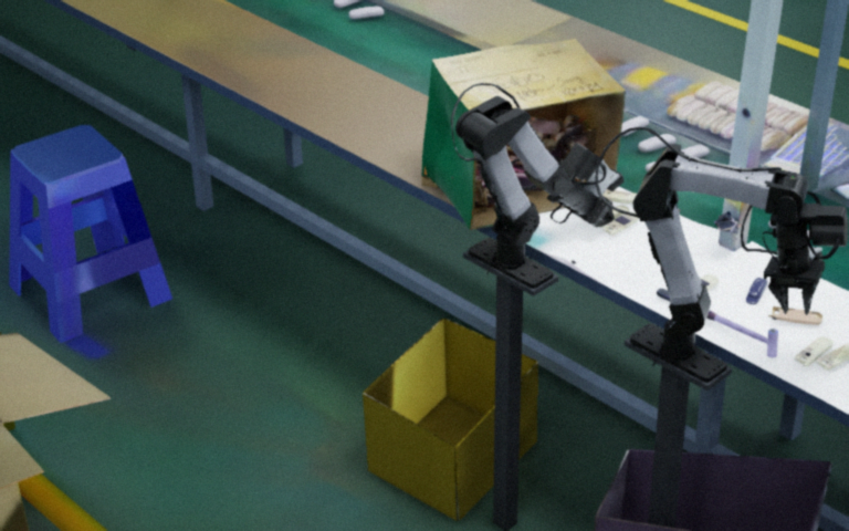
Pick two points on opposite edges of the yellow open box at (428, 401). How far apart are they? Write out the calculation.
Physical span ≈ 46.4 cm
Endpoints: (428, 329), (428, 505)
Span in the image = 505 − 329 = 176 px
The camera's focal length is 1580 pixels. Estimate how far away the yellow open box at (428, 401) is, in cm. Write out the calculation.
Depth = focal length × physical span ÷ span in the image = 1580 × 46.4 ÷ 176 = 416.5 cm
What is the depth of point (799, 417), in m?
4.094
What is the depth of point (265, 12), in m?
4.552
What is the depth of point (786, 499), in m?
3.548
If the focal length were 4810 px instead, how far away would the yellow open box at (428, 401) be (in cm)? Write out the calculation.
Depth = focal length × physical span ÷ span in the image = 4810 × 46.4 ÷ 176 = 1268.1 cm
